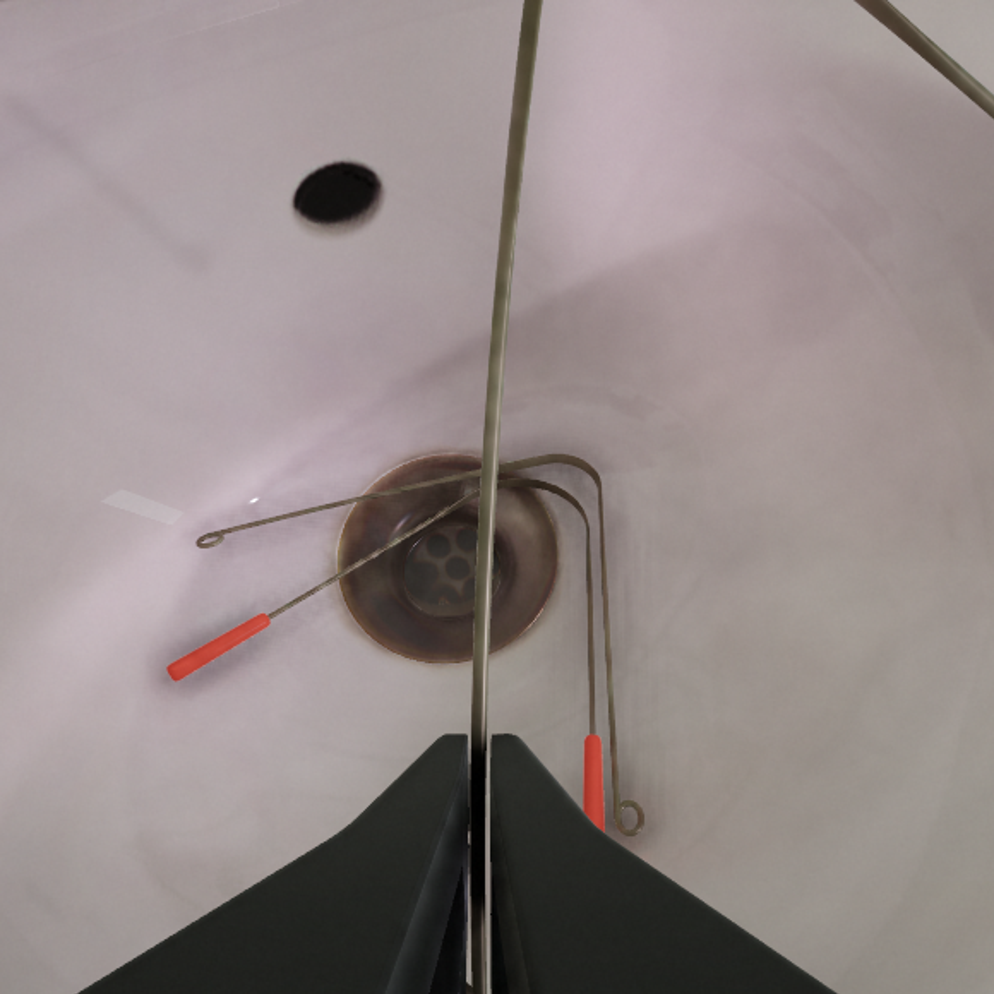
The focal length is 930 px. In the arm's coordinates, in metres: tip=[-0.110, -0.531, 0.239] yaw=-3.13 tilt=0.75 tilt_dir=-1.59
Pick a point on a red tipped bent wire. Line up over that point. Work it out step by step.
Red tipped bent wire: at (592, 808)
Spot straight below the gripper: (473, 849)
Gap right in the image ~ 0.030 m
Gap up in the image ~ 0.010 m
Image right, in the arm's axes = (cos(yaw), sin(yaw)) = (cos(-3.13), sin(-3.13)) = (-1.000, -0.012)
Image up, in the arm's axes = (-sin(yaw), cos(yaw)) = (0.012, -1.000)
Move = gap right * image right + gap up * image up = 0.030 * (-1.000, -0.012) + 0.010 * (0.012, -1.000) = (-0.030, -0.010) m
New position = tip + move = (-0.110, -0.531) + (-0.030, -0.010) = (-0.140, -0.541) m
Length of the move = sqrt((-0.030)**2 + (-0.010)**2) = 0.032 m
Lined up to begin with (within 0.02 m)? 0.032 >= 0.02, so no
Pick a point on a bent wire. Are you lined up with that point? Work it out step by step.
Bent wire: at (585, 465)
Spot straight below the gripper: (473, 849)
Gap right in the image ~ 0.037 m
Gap up in the image ~ 0.126 m
Image right, in the arm's axes = (cos(yaw), sin(yaw)) = (cos(-3.13), sin(-3.13)) = (-1.000, -0.012)
Image up, in the arm's axes = (-sin(yaw), cos(yaw)) = (0.012, -1.000)
Move = gap right * image right + gap up * image up = 0.037 * (-1.000, -0.012) + 0.126 * (0.012, -1.000) = (-0.035, -0.126) m
New position = tip + move = (-0.110, -0.531) + (-0.035, -0.126) = (-0.145, -0.657) m
Length of the move = sqrt((-0.035)**2 + (-0.126)**2) = 0.131 m
Lined up (within 0.02 m)? 0.131 >= 0.02, so no
